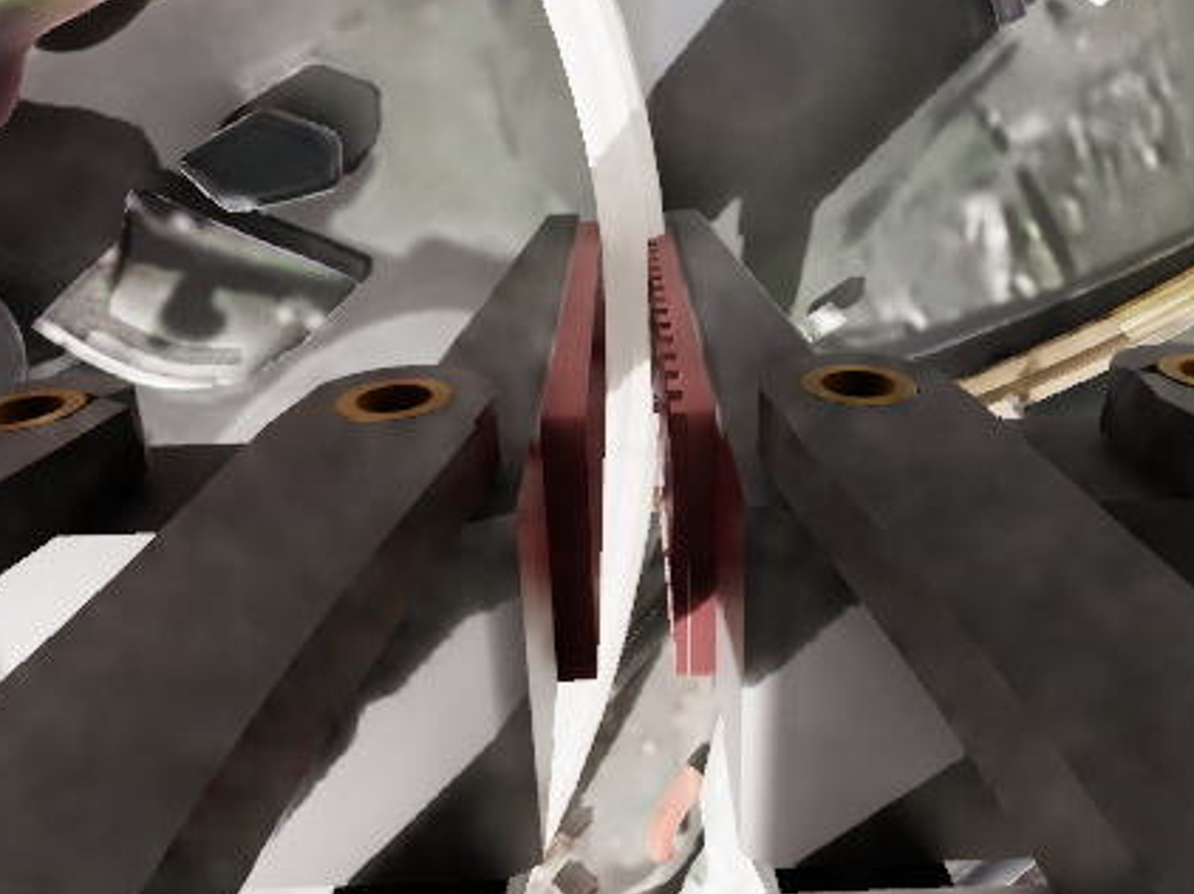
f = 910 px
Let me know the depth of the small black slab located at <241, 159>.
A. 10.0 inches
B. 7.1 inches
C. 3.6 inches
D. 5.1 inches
D

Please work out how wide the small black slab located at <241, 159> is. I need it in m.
0.013 meters.

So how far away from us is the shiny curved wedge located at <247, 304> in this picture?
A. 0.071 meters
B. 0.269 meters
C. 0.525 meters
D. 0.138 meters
D

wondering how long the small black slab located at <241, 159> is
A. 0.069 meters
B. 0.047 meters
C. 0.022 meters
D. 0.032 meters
C

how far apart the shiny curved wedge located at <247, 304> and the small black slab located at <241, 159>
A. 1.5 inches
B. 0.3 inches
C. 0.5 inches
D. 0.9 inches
D

